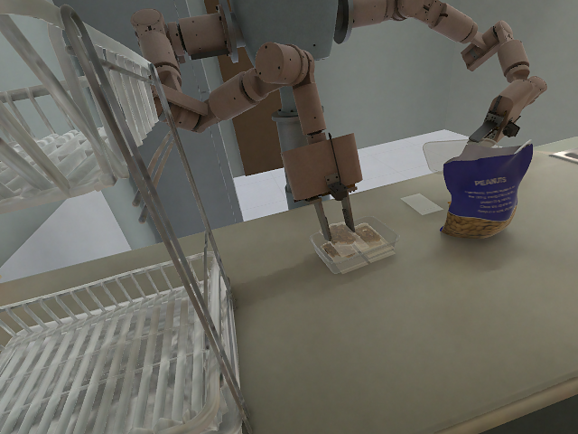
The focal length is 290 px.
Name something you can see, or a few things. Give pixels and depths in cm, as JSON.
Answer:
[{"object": "flat white rectangle", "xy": [424, 209], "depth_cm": 74.1}, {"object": "clear plastic container", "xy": [386, 231], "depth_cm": 63.9}, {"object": "blue peanut pouch", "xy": [483, 172], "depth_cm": 55.0}, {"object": "white dish drying rack", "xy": [41, 183], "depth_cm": 19.7}]

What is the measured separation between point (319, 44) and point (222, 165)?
4.195 feet

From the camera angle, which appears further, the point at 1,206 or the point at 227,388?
the point at 227,388

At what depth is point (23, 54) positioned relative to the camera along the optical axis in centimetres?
14.1

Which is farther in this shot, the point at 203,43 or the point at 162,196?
the point at 162,196

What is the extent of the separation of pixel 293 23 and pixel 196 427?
921 mm

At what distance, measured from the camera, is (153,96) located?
1.865ft

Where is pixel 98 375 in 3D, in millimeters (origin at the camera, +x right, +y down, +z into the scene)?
(-267, 223, 414)

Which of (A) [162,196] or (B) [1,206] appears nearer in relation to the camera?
(B) [1,206]

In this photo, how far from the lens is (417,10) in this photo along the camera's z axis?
0.905 m

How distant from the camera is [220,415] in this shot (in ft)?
1.132

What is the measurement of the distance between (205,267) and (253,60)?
732 millimetres

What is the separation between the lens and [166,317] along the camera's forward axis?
1.601 ft

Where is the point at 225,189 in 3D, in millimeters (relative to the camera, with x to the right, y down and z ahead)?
(-454, -196, 2099)

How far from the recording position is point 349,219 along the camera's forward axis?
60.1 centimetres

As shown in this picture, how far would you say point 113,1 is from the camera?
1.488 m

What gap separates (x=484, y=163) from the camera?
546mm

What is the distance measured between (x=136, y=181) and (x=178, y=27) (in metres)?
0.835
